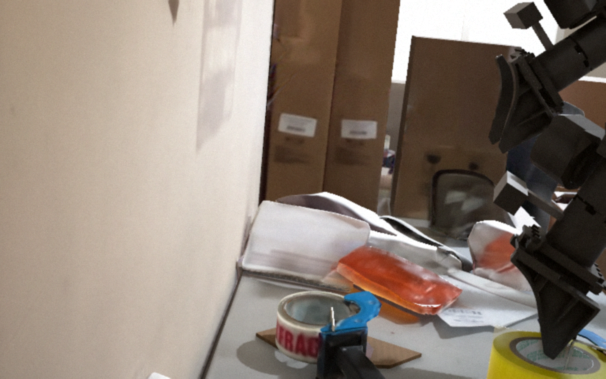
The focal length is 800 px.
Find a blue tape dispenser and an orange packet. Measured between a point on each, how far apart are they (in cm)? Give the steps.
Blue tape dispenser: at (339, 349), depth ≈ 86.5 cm
Orange packet: at (415, 297), depth ≈ 107.3 cm
Offset across the image ≈ 11.5 cm
Depth offset = 107.3 - 86.5 = 20.8 cm
Total distance = √(offset across the image² + depth offset²) = √(11.5² + 20.8²) = 23.8 cm
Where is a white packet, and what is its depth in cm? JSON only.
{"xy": [289, 227], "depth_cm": 124.0}
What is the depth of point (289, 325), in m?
0.894
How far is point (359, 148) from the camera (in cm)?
149.4
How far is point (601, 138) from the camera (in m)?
0.816
